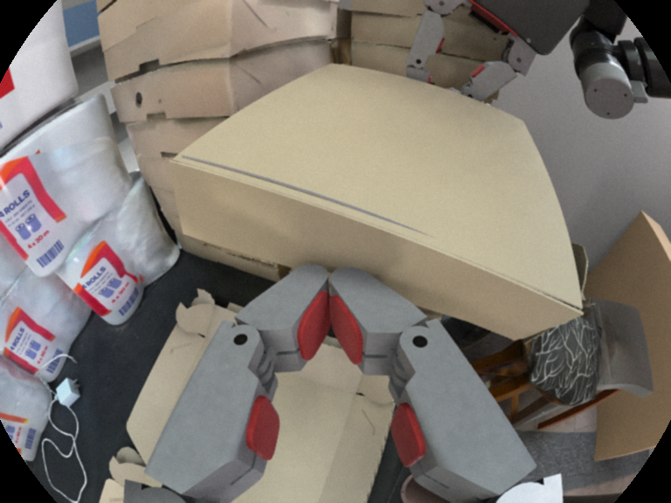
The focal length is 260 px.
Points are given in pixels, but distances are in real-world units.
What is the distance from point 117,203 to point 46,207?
0.402 ft

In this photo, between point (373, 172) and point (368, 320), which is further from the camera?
point (373, 172)

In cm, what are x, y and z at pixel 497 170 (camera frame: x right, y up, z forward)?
(10.5, 5.2, 13.9)

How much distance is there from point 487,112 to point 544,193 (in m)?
0.126

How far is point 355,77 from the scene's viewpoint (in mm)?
222

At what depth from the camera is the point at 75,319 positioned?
313mm

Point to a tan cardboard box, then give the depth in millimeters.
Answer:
(453,182), 126 millimeters

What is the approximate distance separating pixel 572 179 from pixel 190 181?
202.1 centimetres

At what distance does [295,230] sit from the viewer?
0.127 meters

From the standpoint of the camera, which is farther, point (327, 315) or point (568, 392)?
point (568, 392)

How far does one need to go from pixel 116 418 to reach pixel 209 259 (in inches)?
13.83

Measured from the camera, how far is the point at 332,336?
38.0 centimetres

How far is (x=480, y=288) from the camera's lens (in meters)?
0.106

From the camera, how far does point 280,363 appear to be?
0.114 meters

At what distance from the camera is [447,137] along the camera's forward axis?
156mm

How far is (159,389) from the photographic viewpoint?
0.923 ft

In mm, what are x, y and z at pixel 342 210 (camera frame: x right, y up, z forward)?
(3, 18, 108)

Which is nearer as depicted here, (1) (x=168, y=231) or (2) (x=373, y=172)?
(2) (x=373, y=172)
